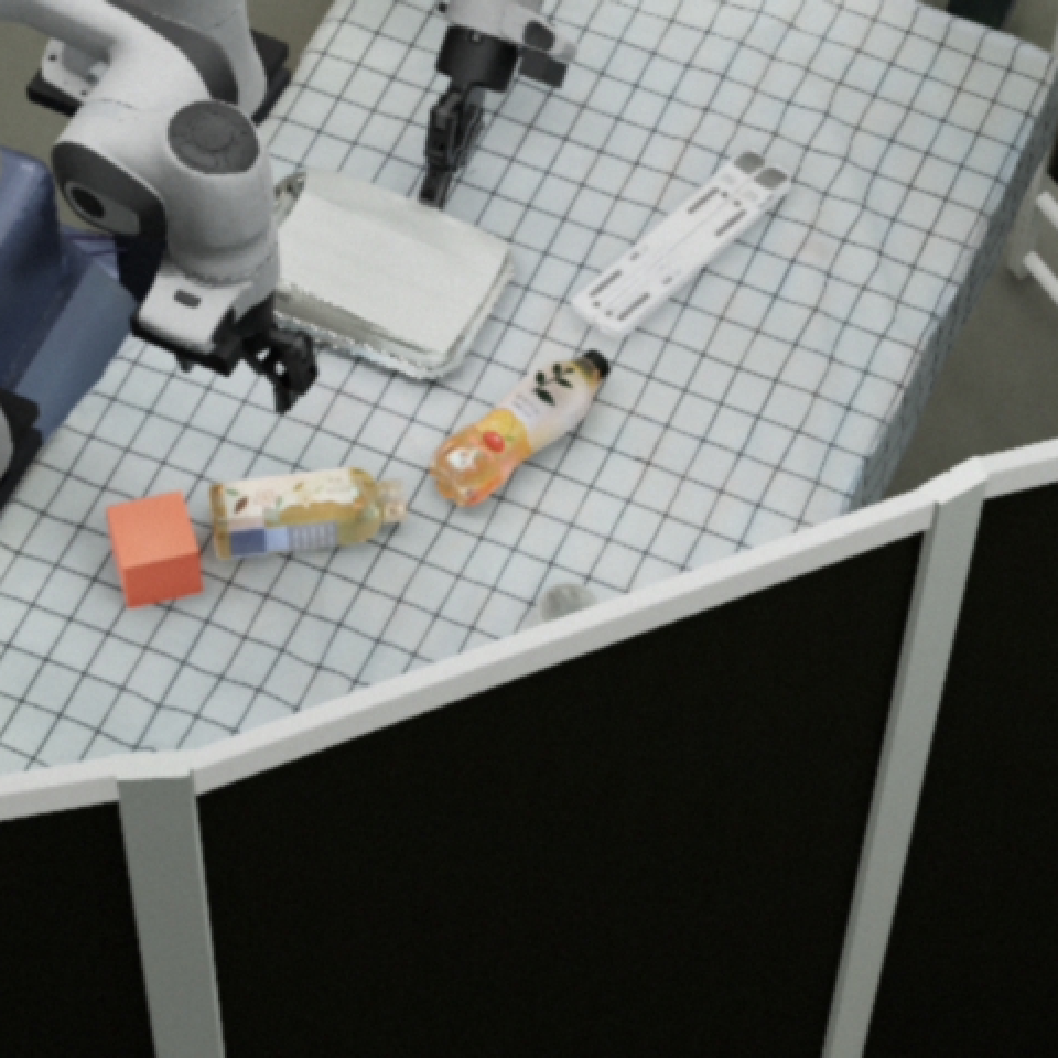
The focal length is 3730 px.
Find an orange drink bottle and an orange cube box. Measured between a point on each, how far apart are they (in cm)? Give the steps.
Orange drink bottle: at (510, 424), depth ~ 349.9 cm
Orange cube box: at (159, 569), depth ~ 338.6 cm
Difference across the image ~ 33.7 cm
Depth difference = 349.9 - 338.6 = 11.3 cm
Total distance = sqrt(difference across the image**2 + depth difference**2) = sqrt(33.7**2 + 11.3**2) = 35.5 cm
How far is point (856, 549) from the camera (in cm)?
233.2
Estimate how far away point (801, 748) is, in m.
2.534
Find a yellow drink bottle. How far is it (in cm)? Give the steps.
Pixel: (256, 512)
Edge pixels: (211, 521), (385, 500)
Size in pixels = sqrt((385 - 211)**2 + (521 - 500)**2) = 175 px
Actual size ~ 16.1 cm
Distance from the camera = focal length * actual size / size in pixels = 3730 * 16.1 / 175 = 343.2 cm
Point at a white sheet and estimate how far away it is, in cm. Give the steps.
Pixel: (448, 272)
Edge pixels: (293, 209), (480, 302)
Size in pixels = sqrt((480 - 293)**2 + (302 - 209)**2) = 209 px
Actual size ~ 21.4 cm
Distance from the camera = focal length * actual size / size in pixels = 3730 * 21.4 / 209 = 381.9 cm
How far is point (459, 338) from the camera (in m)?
3.619
